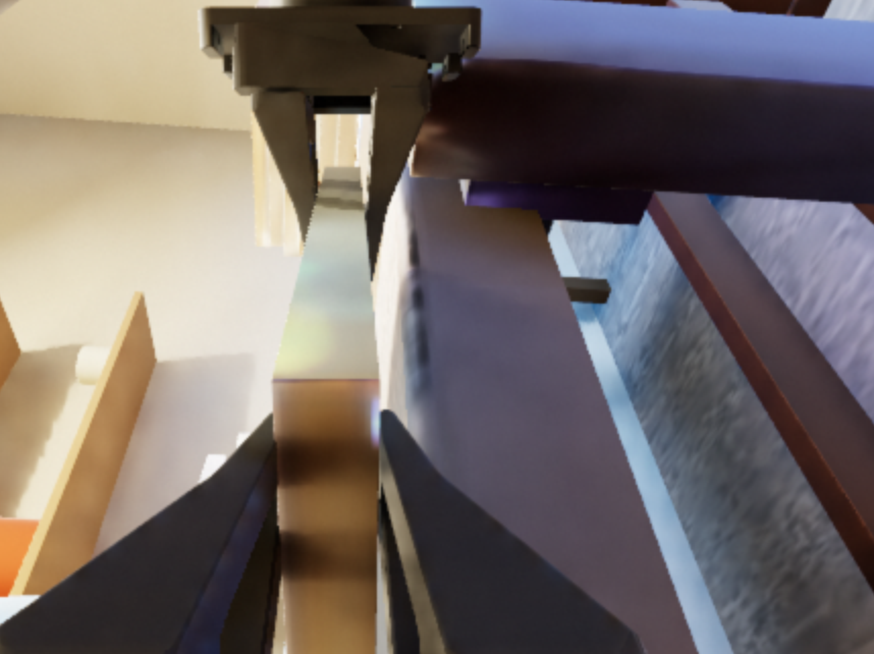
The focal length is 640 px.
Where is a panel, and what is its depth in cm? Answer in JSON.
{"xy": [331, 457], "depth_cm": 11.4}
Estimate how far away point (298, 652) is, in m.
0.132
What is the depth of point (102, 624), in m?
0.062
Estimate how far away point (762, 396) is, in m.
0.854
